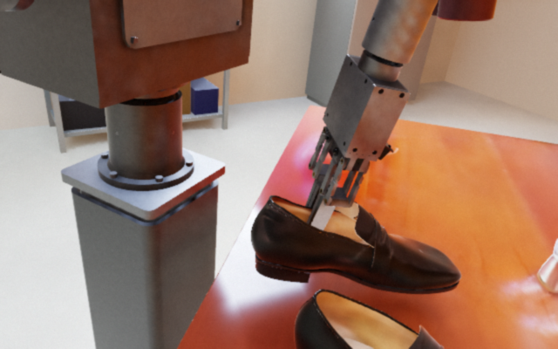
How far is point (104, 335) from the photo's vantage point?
0.715 m

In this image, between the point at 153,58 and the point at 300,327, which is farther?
the point at 153,58

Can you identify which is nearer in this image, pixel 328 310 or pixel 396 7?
pixel 396 7

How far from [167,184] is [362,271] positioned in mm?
279

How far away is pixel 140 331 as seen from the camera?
651 millimetres

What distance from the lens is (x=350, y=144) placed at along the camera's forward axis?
0.427 metres

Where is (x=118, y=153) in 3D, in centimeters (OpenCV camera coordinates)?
(-21.4, -2.8, 56.2)

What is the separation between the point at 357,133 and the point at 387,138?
3.5 centimetres

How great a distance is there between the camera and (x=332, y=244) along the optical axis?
0.478 meters

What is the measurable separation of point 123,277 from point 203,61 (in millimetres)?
332

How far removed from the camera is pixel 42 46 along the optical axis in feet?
1.378

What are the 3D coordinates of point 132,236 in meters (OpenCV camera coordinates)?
(-0.195, 0.083, 0.566)

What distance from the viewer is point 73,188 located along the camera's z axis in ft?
1.995

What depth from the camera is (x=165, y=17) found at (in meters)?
0.446

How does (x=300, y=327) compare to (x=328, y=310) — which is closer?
(x=300, y=327)

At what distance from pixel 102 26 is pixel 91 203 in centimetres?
28.2

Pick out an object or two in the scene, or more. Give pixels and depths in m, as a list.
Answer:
- black loafer (291,242): 0.473 m

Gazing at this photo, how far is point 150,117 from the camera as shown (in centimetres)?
53.6
